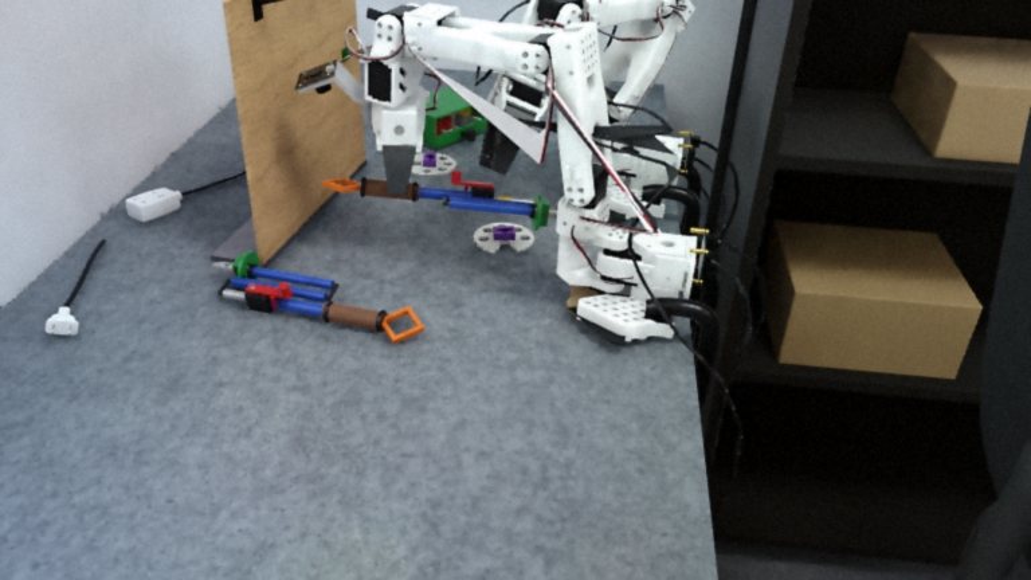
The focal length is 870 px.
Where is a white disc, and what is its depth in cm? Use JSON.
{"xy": [508, 232], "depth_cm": 91.0}
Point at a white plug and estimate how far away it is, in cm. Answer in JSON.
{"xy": [66, 325], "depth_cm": 74.5}
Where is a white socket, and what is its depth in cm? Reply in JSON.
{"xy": [148, 206], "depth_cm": 91.8}
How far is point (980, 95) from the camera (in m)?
1.065
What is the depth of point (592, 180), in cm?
73.1
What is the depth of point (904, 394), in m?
1.281
